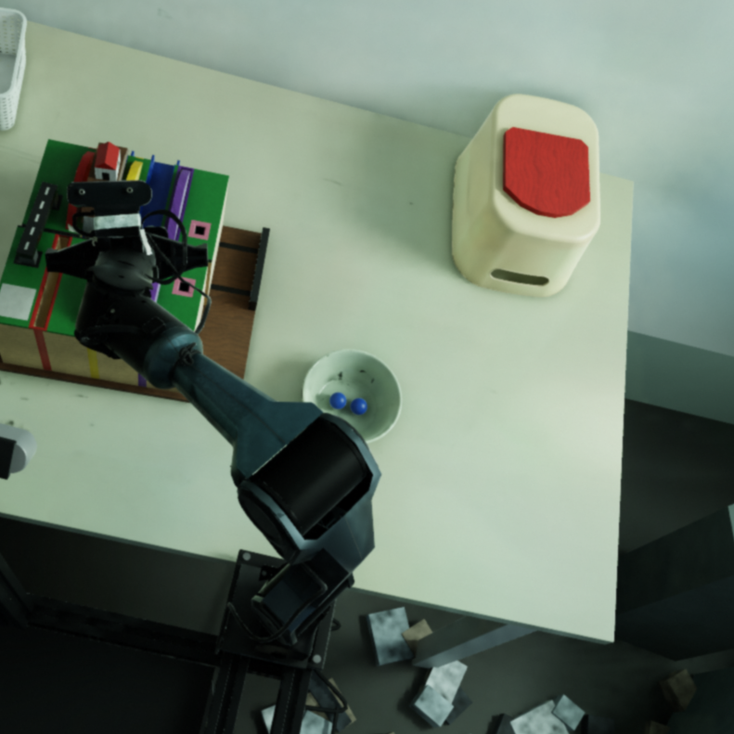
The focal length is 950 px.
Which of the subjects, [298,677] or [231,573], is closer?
[298,677]

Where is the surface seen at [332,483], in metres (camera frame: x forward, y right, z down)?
(0.723, -0.026, 0.088)

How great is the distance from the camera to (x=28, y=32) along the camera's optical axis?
136.4 cm

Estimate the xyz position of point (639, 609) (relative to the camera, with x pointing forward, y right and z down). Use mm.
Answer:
(1765, 499, 442)

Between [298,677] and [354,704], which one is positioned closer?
[298,677]

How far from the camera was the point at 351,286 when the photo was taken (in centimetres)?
131.2

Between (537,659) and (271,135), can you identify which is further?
(537,659)

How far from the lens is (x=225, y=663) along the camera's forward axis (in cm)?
107.7

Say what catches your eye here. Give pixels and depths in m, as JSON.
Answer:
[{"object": "cream bin", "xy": [506, 241], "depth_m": 1.256}, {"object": "straight bridge", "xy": [31, 233], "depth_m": 1.077}, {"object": "red slab", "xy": [548, 159], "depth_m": 1.270}]

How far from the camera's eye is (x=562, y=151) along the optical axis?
1.279m

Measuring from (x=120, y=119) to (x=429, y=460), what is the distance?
2.129 ft

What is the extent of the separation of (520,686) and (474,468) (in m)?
0.839

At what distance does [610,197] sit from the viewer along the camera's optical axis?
1466 millimetres

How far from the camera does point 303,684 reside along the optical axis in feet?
3.563

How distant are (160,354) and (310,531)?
0.622ft

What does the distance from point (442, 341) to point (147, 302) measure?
0.571 meters

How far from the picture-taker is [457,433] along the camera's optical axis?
4.133 feet

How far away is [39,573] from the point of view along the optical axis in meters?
1.798
